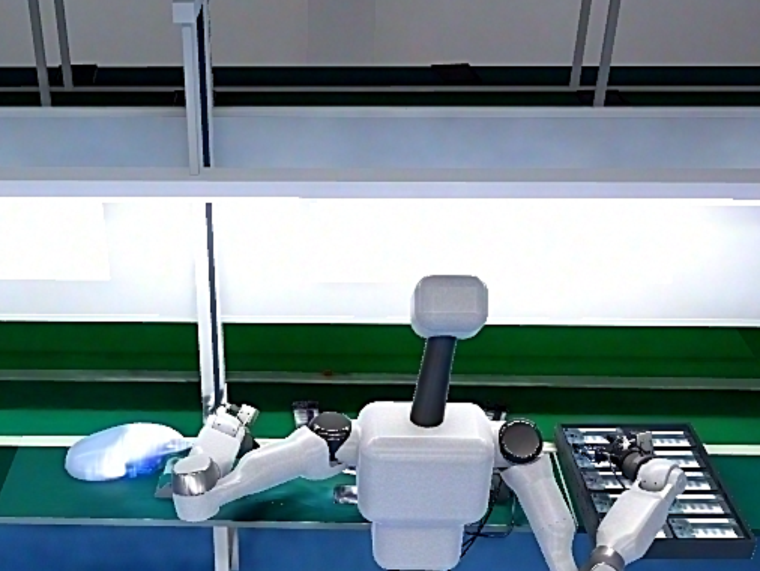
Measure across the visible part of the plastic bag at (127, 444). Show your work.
Physical span ~ 14.8 cm
Opposite edges: (125, 425), (131, 477)
Span in the image = sqrt((131 - 125)**2 + (477 - 425)**2) = 52 px
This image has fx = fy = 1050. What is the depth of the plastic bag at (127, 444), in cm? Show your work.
Depth = focal length * physical span / span in the image = 1050 * 14.8 / 52 = 298.8 cm
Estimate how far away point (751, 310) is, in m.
2.632
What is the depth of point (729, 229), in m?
2.516
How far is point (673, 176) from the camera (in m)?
2.247
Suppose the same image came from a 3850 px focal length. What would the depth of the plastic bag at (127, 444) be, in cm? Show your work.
Depth = focal length * physical span / span in the image = 3850 * 14.8 / 52 = 1095.8 cm
